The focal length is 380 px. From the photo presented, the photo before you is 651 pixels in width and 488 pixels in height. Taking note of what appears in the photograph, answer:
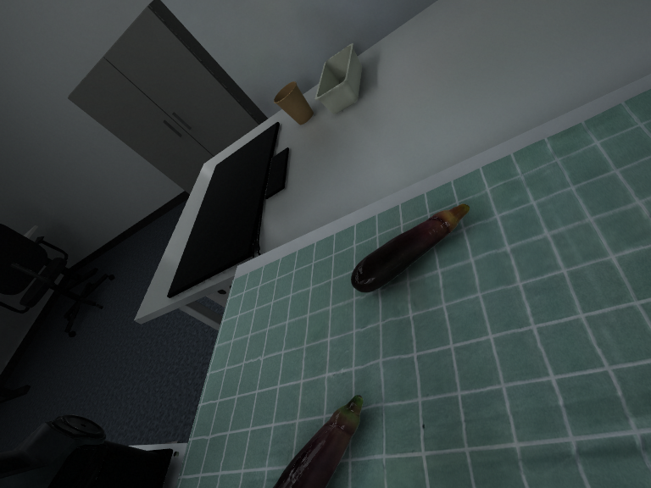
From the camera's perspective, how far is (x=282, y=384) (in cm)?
49.0

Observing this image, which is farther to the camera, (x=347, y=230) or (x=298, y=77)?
(x=298, y=77)

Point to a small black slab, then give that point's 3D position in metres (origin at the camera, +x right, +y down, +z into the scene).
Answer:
[272,185], at (-0.127, -0.142, 0.904)

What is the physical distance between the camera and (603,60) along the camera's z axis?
50.9 centimetres

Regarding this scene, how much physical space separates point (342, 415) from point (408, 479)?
80 mm

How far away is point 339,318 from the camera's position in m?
0.495

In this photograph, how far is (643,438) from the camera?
25.7 cm

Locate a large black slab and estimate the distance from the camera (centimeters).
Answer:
(218, 236), 91.4 centimeters

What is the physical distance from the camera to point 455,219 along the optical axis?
440mm

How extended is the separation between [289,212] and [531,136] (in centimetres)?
47.1

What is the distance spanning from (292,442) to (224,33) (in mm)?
1065

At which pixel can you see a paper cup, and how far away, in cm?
[289,100], 96.6 cm

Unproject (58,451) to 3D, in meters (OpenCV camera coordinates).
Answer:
(-0.288, 0.224, 0.405)

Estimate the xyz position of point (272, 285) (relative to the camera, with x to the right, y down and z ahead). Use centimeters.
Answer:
(-8.9, 7.0, 63.0)

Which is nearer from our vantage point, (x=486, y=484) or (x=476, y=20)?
(x=486, y=484)

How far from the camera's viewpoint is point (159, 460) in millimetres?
518

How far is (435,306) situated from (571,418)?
0.524 ft

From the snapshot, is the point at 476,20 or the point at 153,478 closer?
the point at 153,478

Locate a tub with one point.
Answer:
(340, 76)

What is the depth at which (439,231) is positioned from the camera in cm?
44.5

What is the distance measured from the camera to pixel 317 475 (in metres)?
0.356
